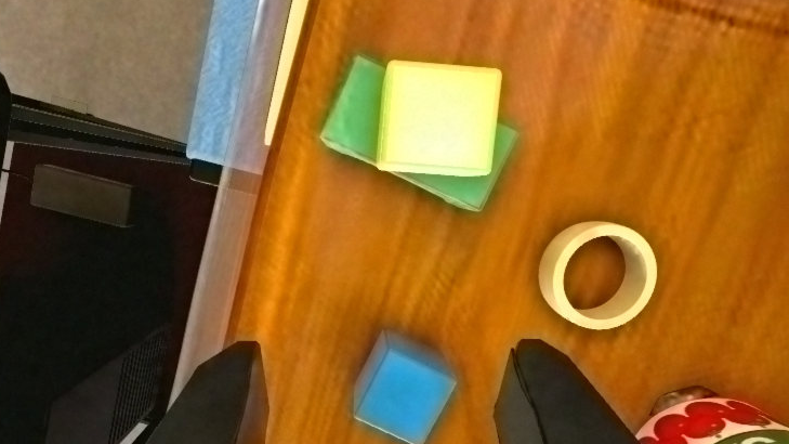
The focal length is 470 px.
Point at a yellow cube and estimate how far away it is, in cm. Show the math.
Position in the image: (428, 109)
Edge pixels: (380, 114), (496, 124)
Apparent span = sqrt((496 - 380)**2 + (124 - 114)**2) = 116 px
Real span ~ 3.2 cm
Depth = focal length * real span / apparent span = 470 * 3.2 / 116 = 13.0 cm
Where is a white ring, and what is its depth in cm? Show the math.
Position in the image: (621, 308)
Edge pixels: (580, 325), (614, 223)
Apparent span = sqrt((614 - 580)**2 + (325 - 223)**2) = 108 px
Real span ~ 4.1 cm
Depth = focal length * real span / apparent span = 470 * 4.1 / 108 = 17.8 cm
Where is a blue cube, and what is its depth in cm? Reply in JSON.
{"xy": [408, 389], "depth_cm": 17.3}
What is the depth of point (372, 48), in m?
0.182
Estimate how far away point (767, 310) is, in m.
0.198
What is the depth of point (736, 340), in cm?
20.0
